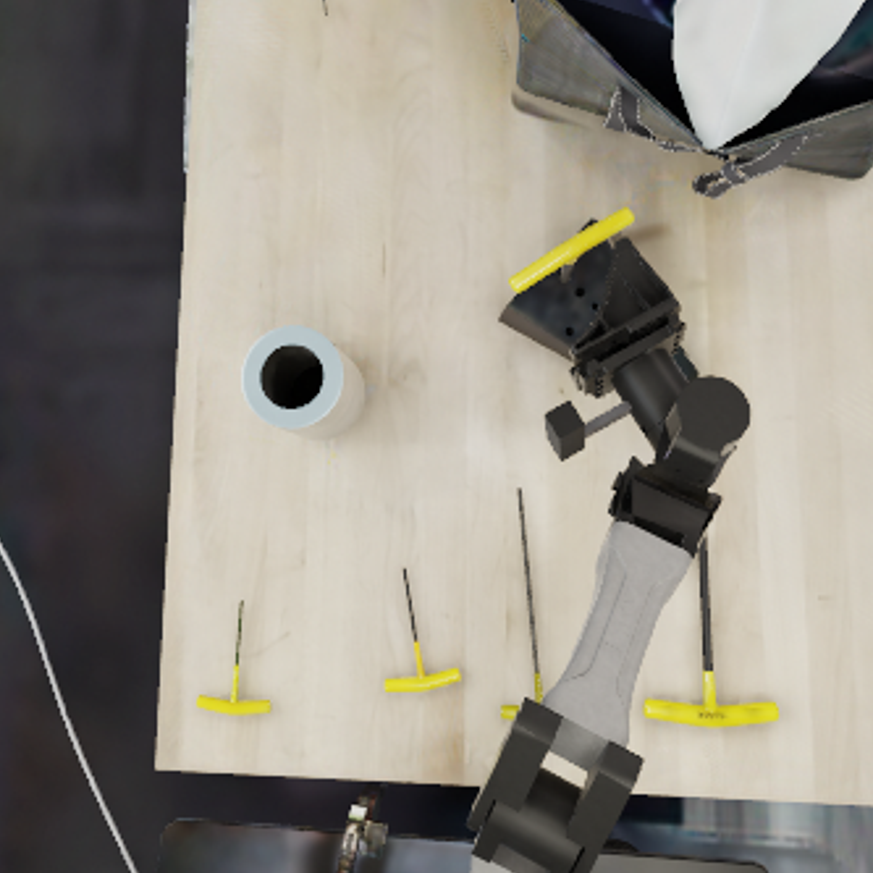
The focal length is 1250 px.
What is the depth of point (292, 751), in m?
1.287
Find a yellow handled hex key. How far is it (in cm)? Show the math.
Location: (591, 234)
Opposite edges: (518, 293), (634, 216)
Size in the image = sqrt((634 - 518)**2 + (293 - 216)**2) = 139 px
Actual size ~ 12.6 cm
Depth = focal length * actual size / size in the image = 1250 * 12.6 / 139 = 113.3 cm
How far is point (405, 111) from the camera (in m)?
1.416
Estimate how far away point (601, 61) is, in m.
1.119
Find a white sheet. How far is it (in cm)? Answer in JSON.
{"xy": [737, 11], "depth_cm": 106.5}
